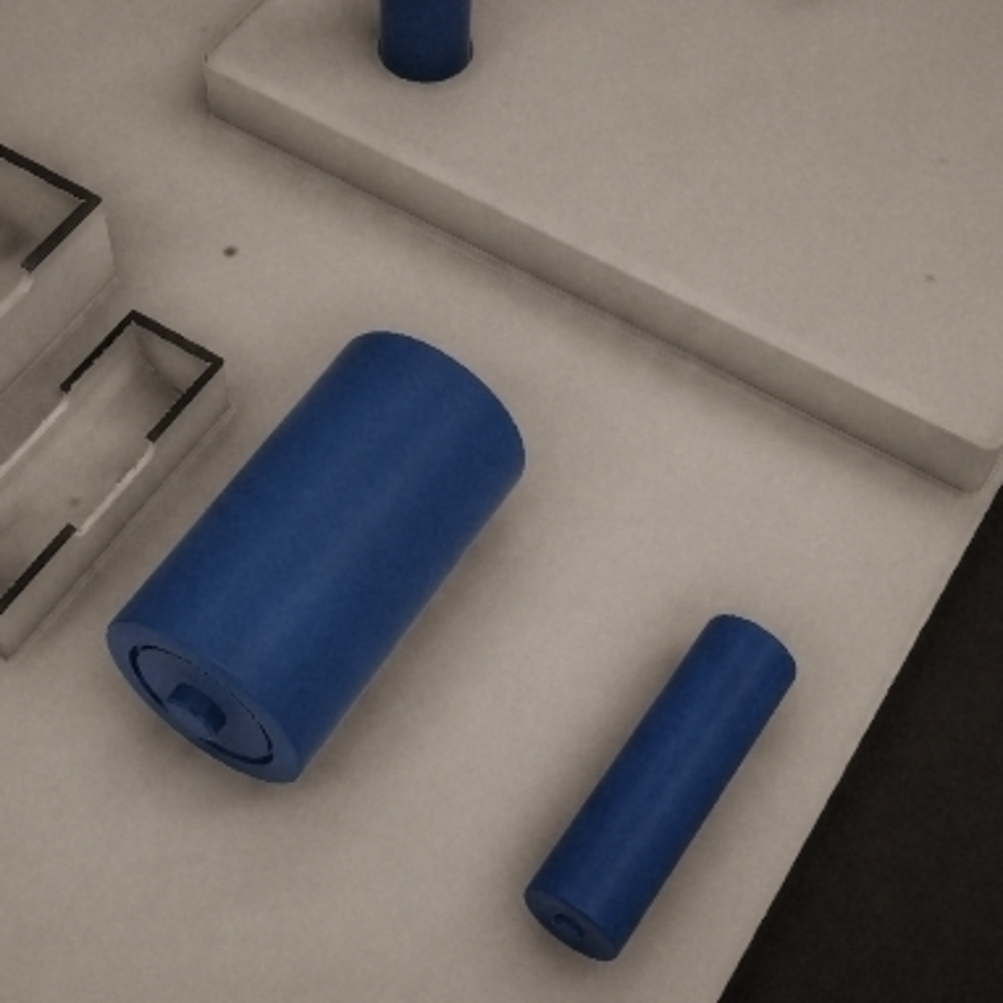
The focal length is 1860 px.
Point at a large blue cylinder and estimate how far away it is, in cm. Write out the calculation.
Location: (240, 623)
Endpoints: (177, 732), (477, 378)
Size in the image = √((477 − 177)² + (732 − 378)²) = 464 px
Physical size ≈ 6.4 cm
Distance = focal length × physical size ÷ size in the image = 1860 × 6.4 ÷ 464 = 25.7 cm
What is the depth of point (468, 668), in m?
0.27
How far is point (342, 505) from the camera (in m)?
0.25
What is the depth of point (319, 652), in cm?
24.3
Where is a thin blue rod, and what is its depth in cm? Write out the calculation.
Location: (689, 757)
Endpoints: (560, 939), (766, 630)
Size in the image = √((766 − 560)² + (939 − 630)²) = 371 px
Physical size ≈ 5.1 cm
Distance = focal length × physical size ÷ size in the image = 1860 × 5.1 ÷ 371 = 25.6 cm
